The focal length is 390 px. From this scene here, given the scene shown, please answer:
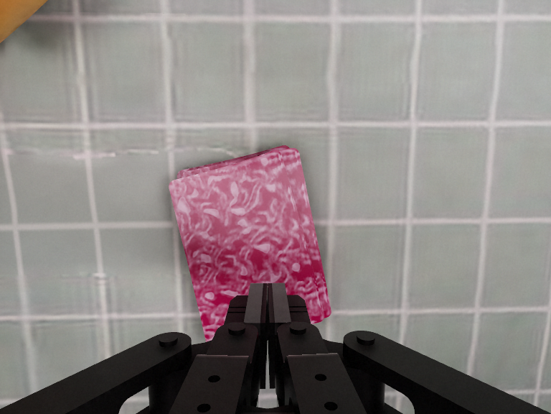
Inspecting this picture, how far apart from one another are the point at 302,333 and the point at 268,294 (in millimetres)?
33

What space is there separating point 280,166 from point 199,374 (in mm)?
114

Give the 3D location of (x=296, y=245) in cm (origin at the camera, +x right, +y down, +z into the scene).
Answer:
(1.0, 1.8, 18.9)

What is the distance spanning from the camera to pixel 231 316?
133mm

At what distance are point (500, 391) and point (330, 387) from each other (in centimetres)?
3.9

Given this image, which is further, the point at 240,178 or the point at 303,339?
the point at 240,178

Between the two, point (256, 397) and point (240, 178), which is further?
point (240, 178)

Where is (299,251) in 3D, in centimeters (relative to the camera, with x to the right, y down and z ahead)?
(1.2, 2.1, 18.9)

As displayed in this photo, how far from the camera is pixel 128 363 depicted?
0.096m

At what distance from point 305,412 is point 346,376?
0.047ft

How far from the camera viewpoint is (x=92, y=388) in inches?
3.40

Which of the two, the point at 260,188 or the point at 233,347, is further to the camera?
the point at 260,188

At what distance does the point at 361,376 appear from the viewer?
0.103m

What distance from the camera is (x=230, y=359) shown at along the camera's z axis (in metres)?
0.089

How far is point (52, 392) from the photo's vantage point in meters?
0.085

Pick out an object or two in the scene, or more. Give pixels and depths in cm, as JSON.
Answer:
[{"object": "playing card", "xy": [293, 174], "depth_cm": 18.5}]

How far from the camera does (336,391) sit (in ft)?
0.255

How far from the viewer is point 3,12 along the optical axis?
12.3 centimetres
